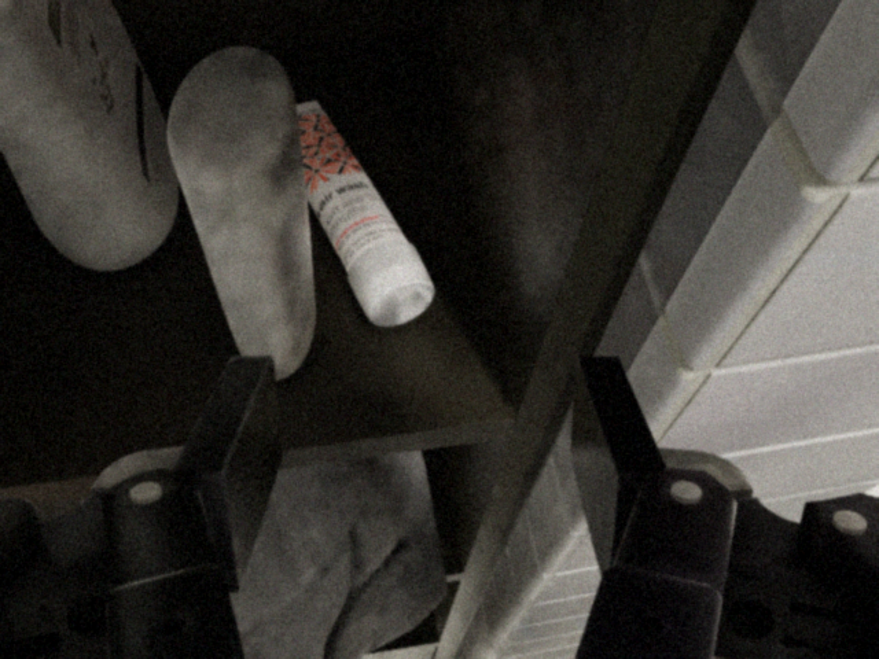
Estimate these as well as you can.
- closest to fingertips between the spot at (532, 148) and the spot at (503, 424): The spot at (532, 148).
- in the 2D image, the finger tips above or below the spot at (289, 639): Above.
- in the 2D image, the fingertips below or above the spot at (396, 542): Above.
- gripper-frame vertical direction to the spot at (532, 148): Up.
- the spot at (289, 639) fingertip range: 0.313 m.
